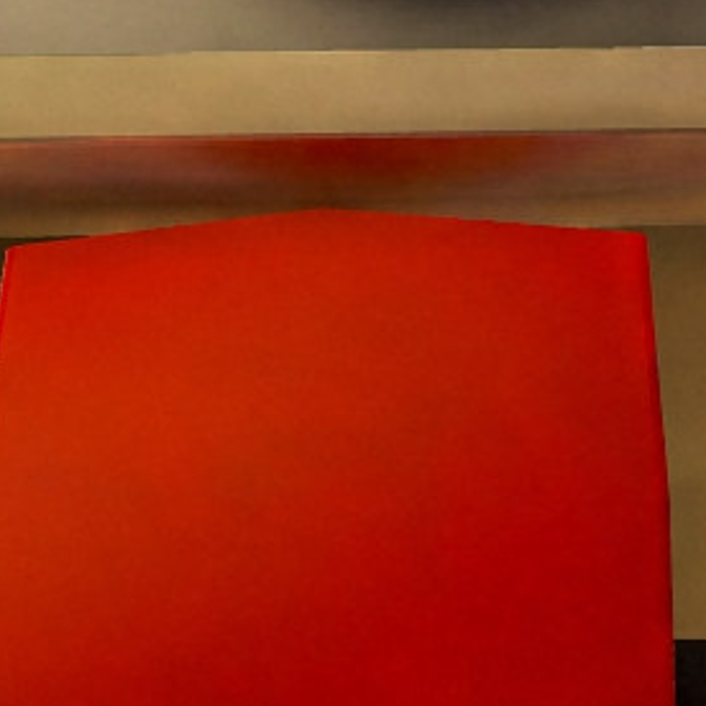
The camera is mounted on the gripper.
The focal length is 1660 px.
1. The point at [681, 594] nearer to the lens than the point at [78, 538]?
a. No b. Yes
a. No
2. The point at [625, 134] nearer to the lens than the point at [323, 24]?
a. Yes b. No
a. Yes
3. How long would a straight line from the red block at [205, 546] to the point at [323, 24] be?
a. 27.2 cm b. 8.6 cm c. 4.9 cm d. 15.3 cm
b. 8.6 cm
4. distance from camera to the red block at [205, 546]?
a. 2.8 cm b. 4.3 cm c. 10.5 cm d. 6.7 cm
d. 6.7 cm
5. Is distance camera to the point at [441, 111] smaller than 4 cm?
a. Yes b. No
b. No
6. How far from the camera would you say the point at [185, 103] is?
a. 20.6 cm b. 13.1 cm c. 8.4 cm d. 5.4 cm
c. 8.4 cm
